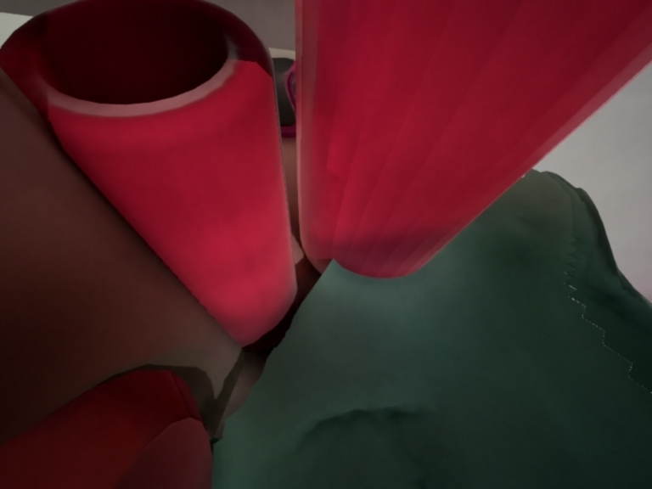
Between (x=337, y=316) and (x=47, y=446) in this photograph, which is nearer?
(x=47, y=446)

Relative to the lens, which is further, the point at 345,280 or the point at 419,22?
the point at 345,280

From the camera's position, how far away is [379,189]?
7.6 cm

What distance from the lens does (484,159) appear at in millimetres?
62

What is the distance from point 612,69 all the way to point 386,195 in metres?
0.045

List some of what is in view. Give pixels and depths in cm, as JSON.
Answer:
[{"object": "red thread cone", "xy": [146, 76], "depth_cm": 5.0}]

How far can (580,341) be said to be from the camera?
0.119 meters

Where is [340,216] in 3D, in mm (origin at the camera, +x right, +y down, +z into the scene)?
(5, -9, 95)

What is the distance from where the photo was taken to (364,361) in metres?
0.097

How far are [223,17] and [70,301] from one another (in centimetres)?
4.4

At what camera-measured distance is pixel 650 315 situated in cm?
13.3

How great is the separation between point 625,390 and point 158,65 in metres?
0.172

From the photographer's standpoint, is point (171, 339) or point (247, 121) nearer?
point (247, 121)

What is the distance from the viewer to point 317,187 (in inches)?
3.71

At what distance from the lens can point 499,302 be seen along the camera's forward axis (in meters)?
0.125

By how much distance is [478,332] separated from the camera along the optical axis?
112 millimetres

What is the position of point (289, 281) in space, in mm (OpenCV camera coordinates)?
(-12, 12, 95)

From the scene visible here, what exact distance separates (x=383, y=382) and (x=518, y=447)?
0.043m
